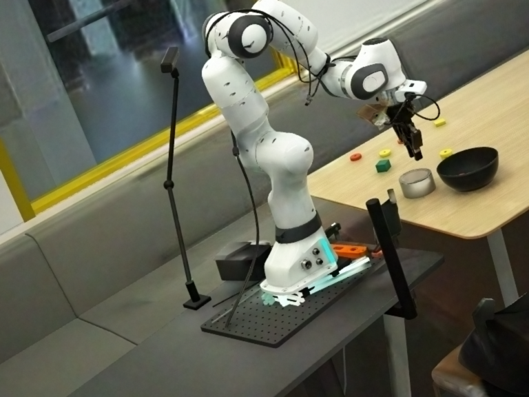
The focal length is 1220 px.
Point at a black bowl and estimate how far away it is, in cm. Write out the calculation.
Position in the image: (488, 158)
Opposite edges: (440, 177), (498, 163)
Size in pixels = √((498 − 440)² + (177 − 163)²) = 60 px
True size ≈ 15.9 cm
Depth = focal length × true size ÷ size in pixels = 1220 × 15.9 ÷ 60 = 323.3 cm
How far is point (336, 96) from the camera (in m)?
3.278
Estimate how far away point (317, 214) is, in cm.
317.7
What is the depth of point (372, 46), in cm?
318.1
